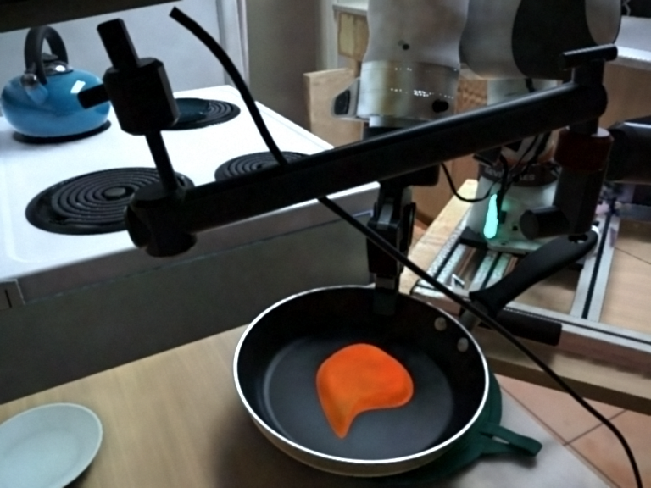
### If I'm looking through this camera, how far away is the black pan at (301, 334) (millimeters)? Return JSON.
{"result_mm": 527}

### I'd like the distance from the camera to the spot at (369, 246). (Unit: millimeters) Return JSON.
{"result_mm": 482}

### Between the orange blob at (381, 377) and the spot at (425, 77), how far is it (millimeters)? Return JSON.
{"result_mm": 254}

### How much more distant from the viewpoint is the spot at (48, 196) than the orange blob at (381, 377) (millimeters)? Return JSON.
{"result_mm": 407}

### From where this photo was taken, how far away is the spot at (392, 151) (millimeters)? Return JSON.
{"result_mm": 289}

